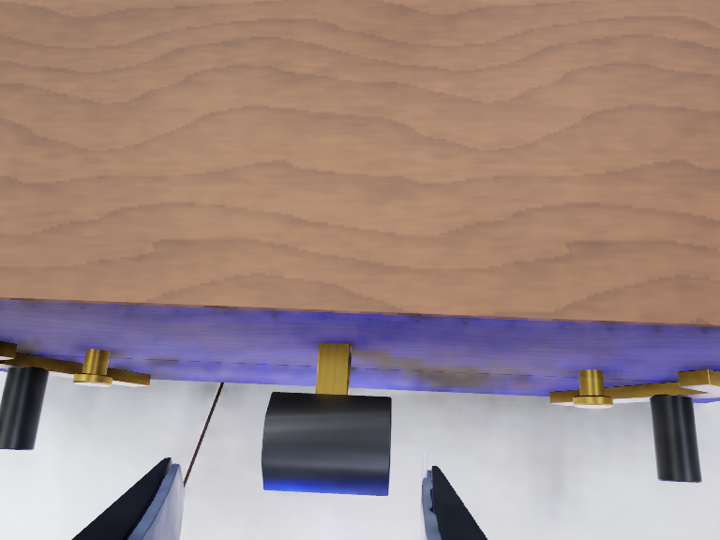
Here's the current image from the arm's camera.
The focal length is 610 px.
Is point (616, 371) further away from the camera than point (293, 422)?
Yes

How far back from the lens is point (142, 255)?
3.7 in

How far is it from point (142, 255) over to point (392, 277)?
1.5 in

